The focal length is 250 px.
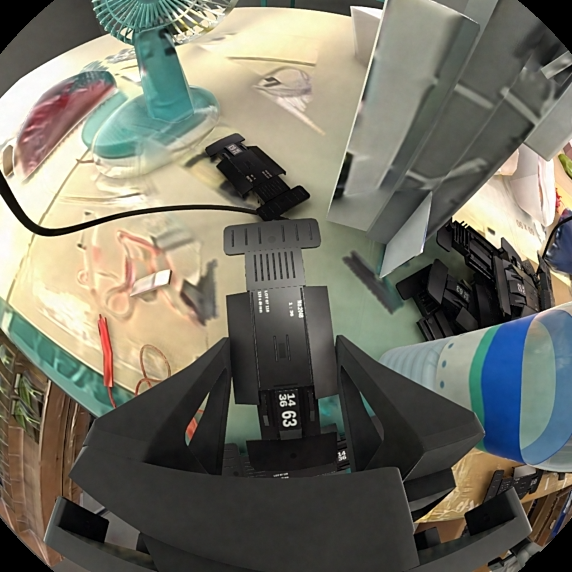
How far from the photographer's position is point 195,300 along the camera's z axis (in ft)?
0.647

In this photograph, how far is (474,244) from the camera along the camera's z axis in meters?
0.202

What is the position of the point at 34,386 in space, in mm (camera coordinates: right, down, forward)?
(-507, 202, 301)

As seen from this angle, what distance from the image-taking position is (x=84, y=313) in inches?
7.43

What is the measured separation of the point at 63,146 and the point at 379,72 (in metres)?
0.478

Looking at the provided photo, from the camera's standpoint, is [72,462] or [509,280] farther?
[72,462]

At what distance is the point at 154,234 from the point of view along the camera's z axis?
21.4cm

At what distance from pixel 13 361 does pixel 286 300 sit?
678mm

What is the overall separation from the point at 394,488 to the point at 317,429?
0.260 ft

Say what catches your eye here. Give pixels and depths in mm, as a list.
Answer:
- flat black component (300, 363): 108 mm
- teal desk fan (163, 119): 224 mm
- dark red pouch (68, 99): 231 mm

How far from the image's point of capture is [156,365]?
18.0cm

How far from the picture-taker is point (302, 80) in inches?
11.92

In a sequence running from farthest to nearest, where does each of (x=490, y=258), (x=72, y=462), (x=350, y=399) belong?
1. (x=72, y=462)
2. (x=490, y=258)
3. (x=350, y=399)

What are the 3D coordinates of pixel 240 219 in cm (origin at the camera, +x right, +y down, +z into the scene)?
(-4.1, -5.9, 22.0)

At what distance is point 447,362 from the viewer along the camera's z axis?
0.307 feet

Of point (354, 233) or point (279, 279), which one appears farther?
point (354, 233)

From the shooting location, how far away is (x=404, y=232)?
6.86 inches

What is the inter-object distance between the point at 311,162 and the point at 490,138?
0.608 ft
